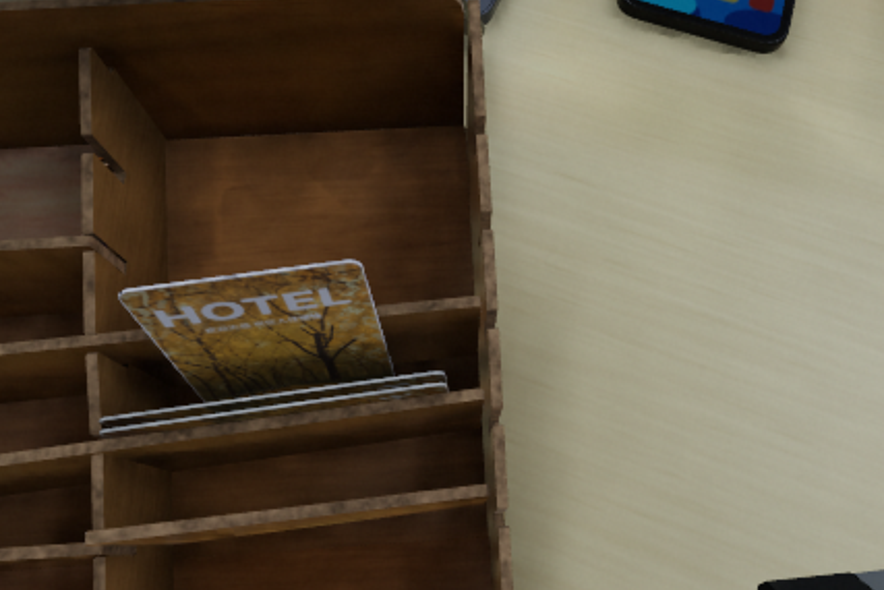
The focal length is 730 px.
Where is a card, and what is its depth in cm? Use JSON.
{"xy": [129, 431], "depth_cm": 17.9}
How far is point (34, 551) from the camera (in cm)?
17.9
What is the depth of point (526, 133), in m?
0.32
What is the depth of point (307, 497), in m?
0.23
